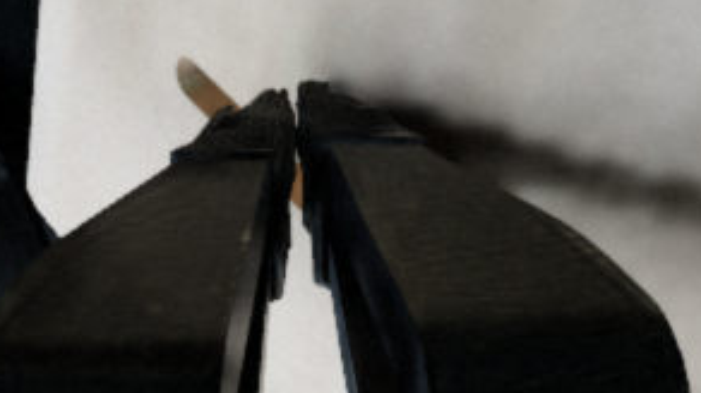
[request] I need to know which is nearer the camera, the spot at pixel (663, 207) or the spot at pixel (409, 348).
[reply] the spot at pixel (409, 348)
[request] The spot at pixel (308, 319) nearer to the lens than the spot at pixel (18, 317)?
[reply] no
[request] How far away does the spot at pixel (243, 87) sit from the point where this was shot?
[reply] 0.161 m
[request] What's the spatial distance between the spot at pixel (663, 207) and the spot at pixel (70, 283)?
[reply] 0.065 m
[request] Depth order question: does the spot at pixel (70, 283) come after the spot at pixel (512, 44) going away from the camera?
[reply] no
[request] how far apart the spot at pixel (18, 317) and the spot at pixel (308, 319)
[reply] 0.096 m
